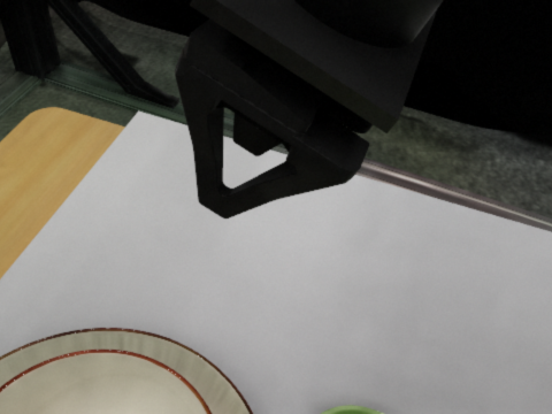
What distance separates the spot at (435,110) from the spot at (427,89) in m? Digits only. 0.06
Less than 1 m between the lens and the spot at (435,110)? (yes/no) no
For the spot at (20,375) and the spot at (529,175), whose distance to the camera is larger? spot at (529,175)
